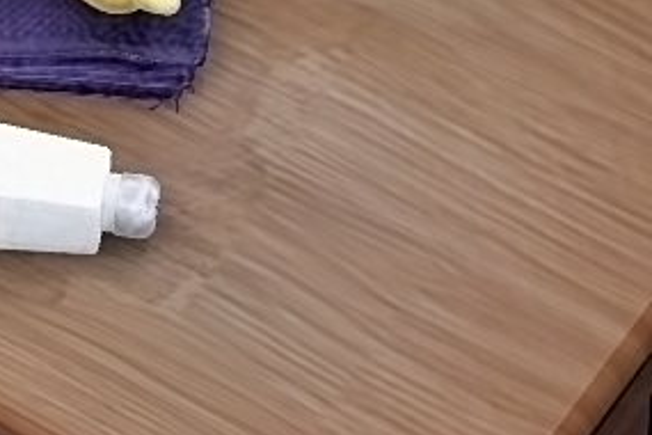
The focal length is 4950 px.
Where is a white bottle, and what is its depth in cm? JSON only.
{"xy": [21, 175], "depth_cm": 171.0}
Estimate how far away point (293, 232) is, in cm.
172.7
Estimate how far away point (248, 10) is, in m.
1.799
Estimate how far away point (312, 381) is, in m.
1.682
